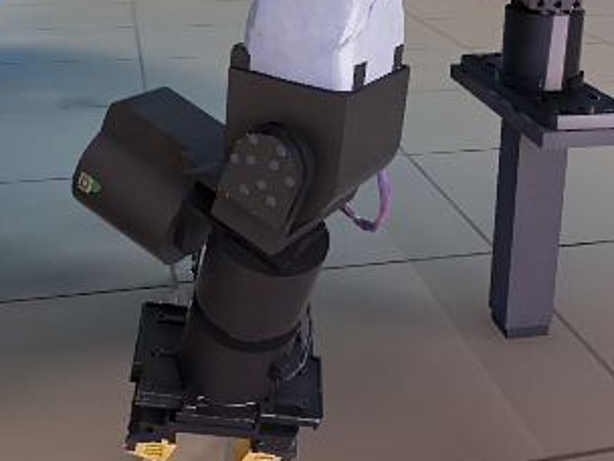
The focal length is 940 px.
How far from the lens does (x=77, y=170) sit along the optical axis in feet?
1.536

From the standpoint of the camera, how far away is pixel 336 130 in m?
0.382

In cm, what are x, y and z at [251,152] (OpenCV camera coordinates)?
(-2.3, -3.2, 39.0)

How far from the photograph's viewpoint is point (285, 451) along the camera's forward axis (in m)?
0.527

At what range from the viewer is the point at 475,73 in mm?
777

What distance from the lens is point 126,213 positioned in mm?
461

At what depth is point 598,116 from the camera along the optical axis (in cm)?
64.2

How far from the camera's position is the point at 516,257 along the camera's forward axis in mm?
767

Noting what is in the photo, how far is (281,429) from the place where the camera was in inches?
20.53

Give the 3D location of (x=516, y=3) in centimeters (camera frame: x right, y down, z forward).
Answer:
(16.2, -17.5, 70.2)

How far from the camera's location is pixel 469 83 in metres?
0.778

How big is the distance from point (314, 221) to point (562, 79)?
0.347 meters

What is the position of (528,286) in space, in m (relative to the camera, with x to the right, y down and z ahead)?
(0.186, 0.046, 0.780)
